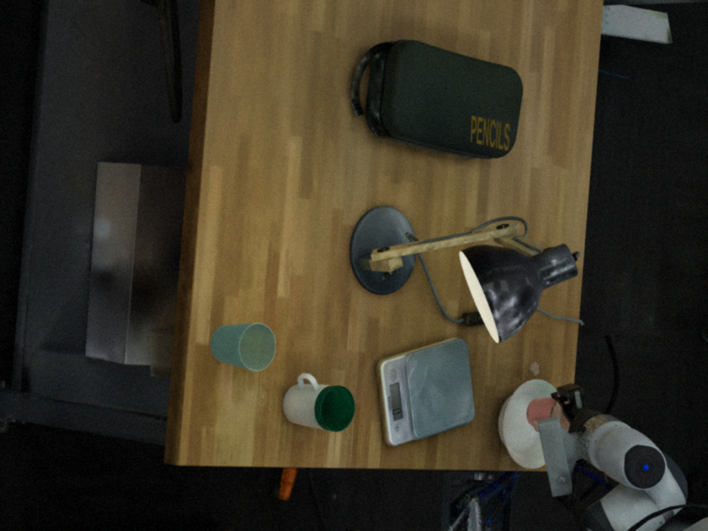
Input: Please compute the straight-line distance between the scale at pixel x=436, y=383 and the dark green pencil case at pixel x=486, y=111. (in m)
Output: 0.47
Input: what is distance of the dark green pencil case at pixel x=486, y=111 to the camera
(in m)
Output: 3.92
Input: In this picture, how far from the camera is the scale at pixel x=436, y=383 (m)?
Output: 3.94
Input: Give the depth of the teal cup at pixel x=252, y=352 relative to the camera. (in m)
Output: 3.65
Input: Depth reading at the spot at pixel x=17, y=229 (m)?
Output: 4.24
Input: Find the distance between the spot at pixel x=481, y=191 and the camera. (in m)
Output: 4.03
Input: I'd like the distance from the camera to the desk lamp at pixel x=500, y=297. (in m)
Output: 3.39
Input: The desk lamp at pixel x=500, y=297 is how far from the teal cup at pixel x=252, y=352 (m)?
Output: 0.47
